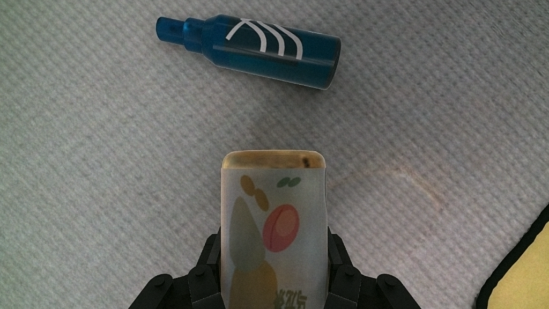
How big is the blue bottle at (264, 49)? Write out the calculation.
True size ≈ 14.7 cm
Edge pixels: (156, 28), (337, 64)
Size in the image = √((337 − 156)² + (64 − 28)²) = 185 px
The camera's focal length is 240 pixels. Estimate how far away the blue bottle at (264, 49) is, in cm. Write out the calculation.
Distance from the camera = focal length × true size ÷ size in the image = 240 × 14.7 ÷ 185 = 19.1 cm
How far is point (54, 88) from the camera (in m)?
0.219
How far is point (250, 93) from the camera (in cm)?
21.9
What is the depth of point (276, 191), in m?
0.120
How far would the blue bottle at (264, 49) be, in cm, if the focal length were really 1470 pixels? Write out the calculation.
Distance from the camera = focal length × true size ÷ size in the image = 1470 × 14.7 ÷ 185 = 116.8 cm
